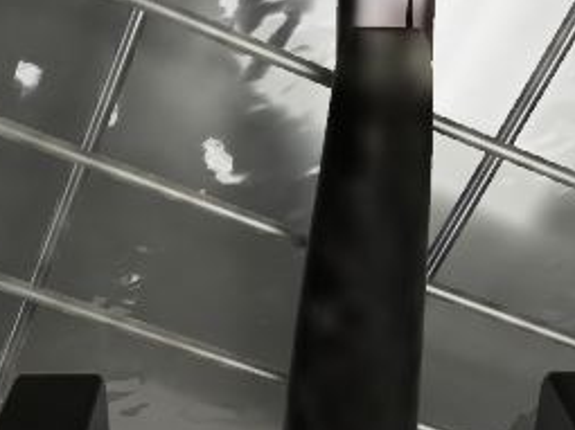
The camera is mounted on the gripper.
[INFO] 3D distance between pixel 384,185 and pixel 411,374: 0.033 m
[INFO] lens-to-pixel 384,185 distance: 0.129 m
[INFO] pixel 319,275 camera range: 0.136 m
[INFO] pixel 357,388 depth value: 0.140 m
